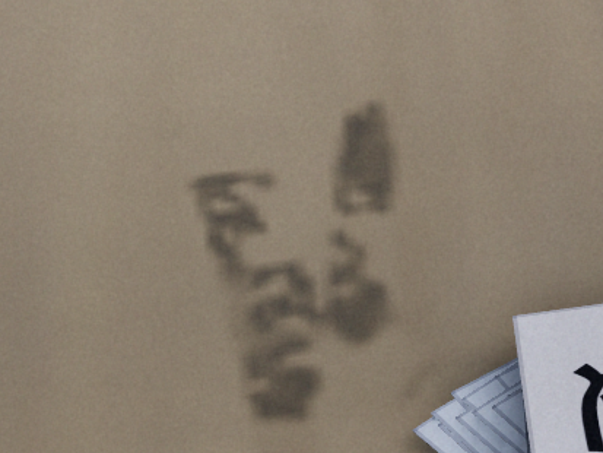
I want to know how far the spot at <227, 431> is from the camera. [centimetres] Answer in JSON.
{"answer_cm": 54.1}
At what distance from the camera does the spot at <136, 326> appear in centimetres? Answer in JSON.
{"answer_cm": 55.9}
Where along the depth axis is the spot at <476, 417>, counting from the camera in centimetres? Answer in JSON.
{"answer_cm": 53.3}
What is the distance between the camera and the spot at <165, 110> in centimetres? Answer in JSON.
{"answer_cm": 59.1}
